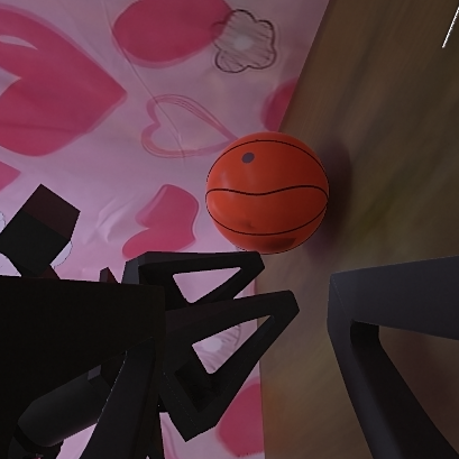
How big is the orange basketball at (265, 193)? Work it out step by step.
Real size: about 12.0 cm
Edges: (223, 236), (311, 149)
Size in pixels = sqrt((311 - 223)^2 + (236 - 149)^2) = 124 px
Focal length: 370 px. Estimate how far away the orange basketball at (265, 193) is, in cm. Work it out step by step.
Distance from the camera = focal length * real size / size in pixels = 370 * 12.0 / 124 = 35.8 cm
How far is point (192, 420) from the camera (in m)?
0.180
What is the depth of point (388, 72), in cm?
29.9
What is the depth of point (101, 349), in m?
0.044
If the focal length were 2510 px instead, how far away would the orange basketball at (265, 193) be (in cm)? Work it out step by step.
Distance from the camera = focal length * real size / size in pixels = 2510 * 12.0 / 124 = 242.9 cm
